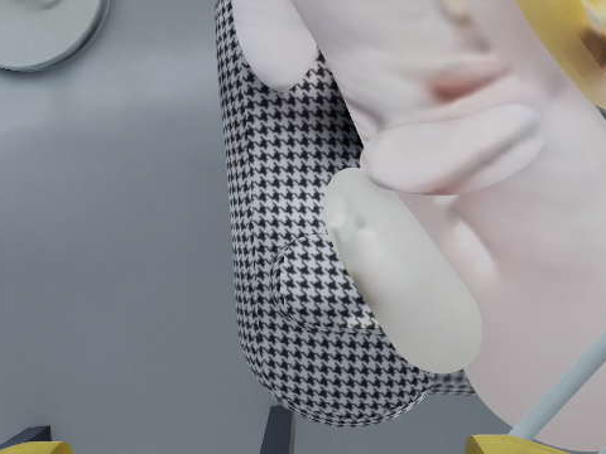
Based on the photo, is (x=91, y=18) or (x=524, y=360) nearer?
(x=524, y=360)

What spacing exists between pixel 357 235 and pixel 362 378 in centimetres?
21.4

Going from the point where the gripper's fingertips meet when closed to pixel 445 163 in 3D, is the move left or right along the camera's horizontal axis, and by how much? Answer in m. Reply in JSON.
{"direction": "right", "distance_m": 0.145}

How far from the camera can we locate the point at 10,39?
1.43m

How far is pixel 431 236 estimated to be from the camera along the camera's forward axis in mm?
830

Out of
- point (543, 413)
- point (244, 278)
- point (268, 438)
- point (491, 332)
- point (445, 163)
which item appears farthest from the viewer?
point (268, 438)

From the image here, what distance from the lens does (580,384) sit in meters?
0.26

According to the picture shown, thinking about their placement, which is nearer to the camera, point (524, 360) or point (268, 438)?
point (524, 360)

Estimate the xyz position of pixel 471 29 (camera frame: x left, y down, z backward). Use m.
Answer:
(-0.172, -0.202, -0.796)

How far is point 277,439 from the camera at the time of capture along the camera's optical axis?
1165 mm

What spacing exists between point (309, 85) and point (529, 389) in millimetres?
417

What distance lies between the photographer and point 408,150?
783 millimetres

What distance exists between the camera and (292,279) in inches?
35.61

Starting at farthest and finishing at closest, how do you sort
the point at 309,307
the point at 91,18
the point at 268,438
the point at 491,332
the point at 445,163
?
1. the point at 91,18
2. the point at 268,438
3. the point at 309,307
4. the point at 491,332
5. the point at 445,163

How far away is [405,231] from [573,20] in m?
0.26

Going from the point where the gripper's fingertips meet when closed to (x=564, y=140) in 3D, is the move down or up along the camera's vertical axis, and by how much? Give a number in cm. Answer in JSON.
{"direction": "up", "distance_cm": 11.9}

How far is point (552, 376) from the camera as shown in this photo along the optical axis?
0.81 metres

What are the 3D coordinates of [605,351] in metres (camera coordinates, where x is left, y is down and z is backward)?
(-0.102, 0.042, -0.264)

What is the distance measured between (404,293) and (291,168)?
227 mm

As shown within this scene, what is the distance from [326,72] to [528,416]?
0.68 meters

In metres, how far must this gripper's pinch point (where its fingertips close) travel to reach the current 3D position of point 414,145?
0.70

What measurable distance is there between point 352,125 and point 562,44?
252mm

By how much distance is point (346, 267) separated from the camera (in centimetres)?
85.4

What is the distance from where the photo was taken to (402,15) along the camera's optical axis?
0.79 meters

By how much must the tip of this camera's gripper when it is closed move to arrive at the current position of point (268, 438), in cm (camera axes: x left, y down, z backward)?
(4.9, 29.3, -108.3)

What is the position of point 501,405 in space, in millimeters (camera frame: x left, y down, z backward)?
(-218, 196, -853)

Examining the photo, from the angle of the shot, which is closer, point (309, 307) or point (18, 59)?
point (309, 307)
